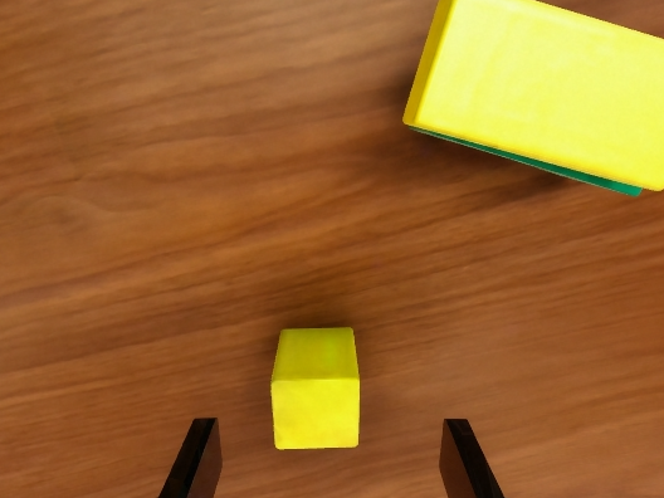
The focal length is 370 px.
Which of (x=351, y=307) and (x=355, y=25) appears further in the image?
(x=351, y=307)

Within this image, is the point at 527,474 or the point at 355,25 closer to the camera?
the point at 355,25

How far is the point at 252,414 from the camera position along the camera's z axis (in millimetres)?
165

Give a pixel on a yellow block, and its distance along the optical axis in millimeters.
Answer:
[638,111], 79 millimeters

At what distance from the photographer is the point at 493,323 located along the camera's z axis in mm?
150

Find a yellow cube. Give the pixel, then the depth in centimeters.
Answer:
(315, 419), 12.6 centimeters

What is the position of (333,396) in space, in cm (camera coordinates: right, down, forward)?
(0.1, 4.8, 12.3)

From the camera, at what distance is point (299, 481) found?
17.9 cm

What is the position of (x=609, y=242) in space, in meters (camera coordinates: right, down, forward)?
(0.102, -0.003, 0.138)

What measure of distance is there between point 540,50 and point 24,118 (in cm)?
15.2

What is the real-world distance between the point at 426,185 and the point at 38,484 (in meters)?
0.22

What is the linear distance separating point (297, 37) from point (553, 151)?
0.265ft

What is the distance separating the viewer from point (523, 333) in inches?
5.96

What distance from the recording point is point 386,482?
179mm

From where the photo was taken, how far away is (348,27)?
112mm

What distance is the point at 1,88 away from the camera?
11.7 cm

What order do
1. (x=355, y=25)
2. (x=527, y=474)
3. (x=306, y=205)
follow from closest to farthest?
(x=355, y=25), (x=306, y=205), (x=527, y=474)

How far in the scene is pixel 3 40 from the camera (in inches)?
4.40

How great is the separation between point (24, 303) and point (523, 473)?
227 millimetres
